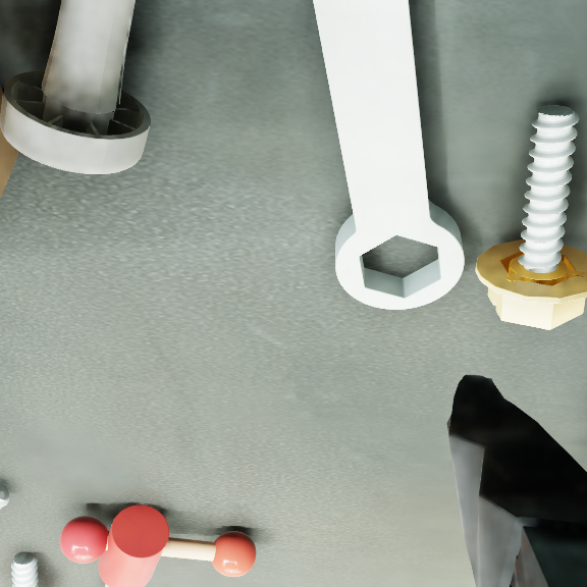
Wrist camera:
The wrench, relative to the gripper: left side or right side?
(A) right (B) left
(A) right

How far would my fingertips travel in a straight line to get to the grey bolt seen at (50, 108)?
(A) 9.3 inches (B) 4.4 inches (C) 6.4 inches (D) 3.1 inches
(B) 4.4 inches

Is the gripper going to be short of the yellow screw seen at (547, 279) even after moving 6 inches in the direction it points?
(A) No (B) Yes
(A) No

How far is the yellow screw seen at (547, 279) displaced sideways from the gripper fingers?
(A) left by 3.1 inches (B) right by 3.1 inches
(B) right by 3.1 inches

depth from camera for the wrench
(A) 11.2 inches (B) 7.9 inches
(B) 7.9 inches

